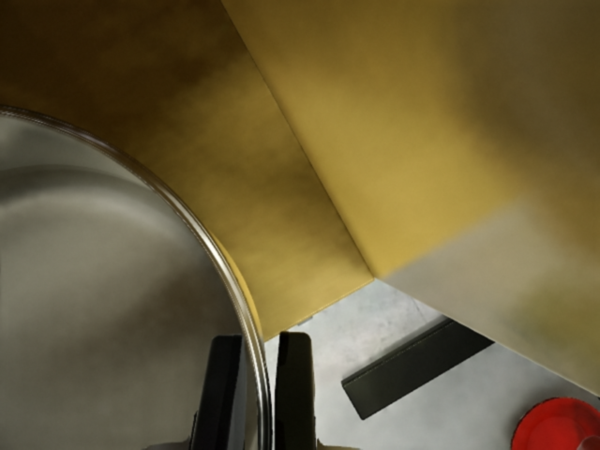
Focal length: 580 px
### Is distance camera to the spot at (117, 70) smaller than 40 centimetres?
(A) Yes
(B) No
A

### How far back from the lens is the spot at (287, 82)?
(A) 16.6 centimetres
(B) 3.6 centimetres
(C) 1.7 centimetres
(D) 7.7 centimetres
A

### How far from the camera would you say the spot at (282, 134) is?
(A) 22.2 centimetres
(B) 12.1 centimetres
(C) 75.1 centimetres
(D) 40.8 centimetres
A

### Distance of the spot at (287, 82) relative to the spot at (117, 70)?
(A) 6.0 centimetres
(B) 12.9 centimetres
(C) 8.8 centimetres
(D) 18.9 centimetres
C

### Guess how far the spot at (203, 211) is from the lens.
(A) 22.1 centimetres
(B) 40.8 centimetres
A

